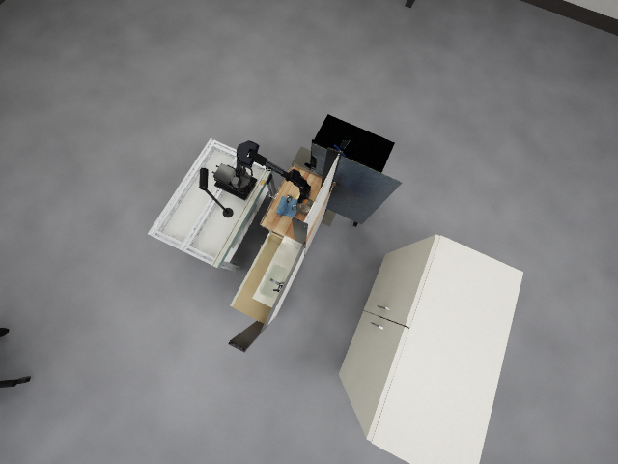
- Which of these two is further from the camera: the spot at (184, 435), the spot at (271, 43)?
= spot at (271, 43)
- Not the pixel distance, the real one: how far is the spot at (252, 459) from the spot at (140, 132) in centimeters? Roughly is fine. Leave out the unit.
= 249
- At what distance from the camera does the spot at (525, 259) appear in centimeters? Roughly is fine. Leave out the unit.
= 174
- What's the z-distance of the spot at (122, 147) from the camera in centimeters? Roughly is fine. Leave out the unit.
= 185
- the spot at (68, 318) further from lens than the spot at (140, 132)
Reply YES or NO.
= NO.
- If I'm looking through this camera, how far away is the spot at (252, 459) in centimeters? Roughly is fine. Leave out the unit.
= 139
